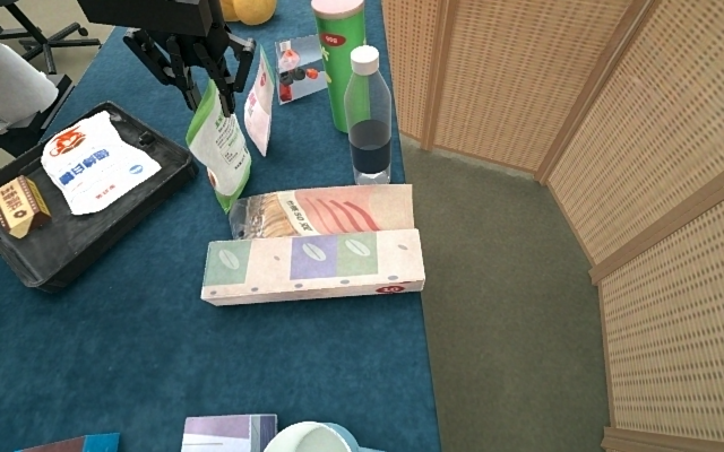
[request] Give me the depth of the clear plastic bottle at 364,151.
[reply] That's 428 mm.
[request] what's the real distance the clear plastic bottle at 364,151 to the seasoning box at 17,218
[reply] About 554 mm.
[request] Relative to the white sugar bag at 89,144, how far back does the point at 718,104 sit?
[reply] Around 144 mm, I think.
[request] Which one is deeper in the image, the point at 147,46 or the seasoning box at 17,218?
[reply] The seasoning box at 17,218 is the more distant one.
